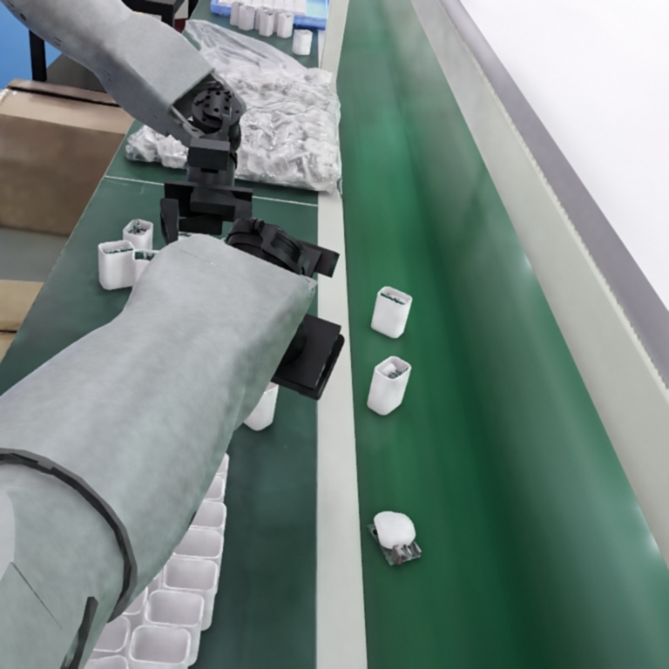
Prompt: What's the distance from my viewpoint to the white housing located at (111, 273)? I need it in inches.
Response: 39.6 inches

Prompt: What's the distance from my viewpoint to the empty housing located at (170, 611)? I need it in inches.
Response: 24.4 inches

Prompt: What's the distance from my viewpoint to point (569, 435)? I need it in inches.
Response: 36.9 inches

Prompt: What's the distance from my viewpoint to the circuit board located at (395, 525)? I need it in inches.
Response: 29.5 inches

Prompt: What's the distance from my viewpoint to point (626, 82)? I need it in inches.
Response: 20.6 inches

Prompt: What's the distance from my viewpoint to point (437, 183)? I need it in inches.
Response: 58.6 inches

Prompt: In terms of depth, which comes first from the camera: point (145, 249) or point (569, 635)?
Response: Point (569, 635)

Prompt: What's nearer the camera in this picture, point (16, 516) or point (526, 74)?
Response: Point (16, 516)

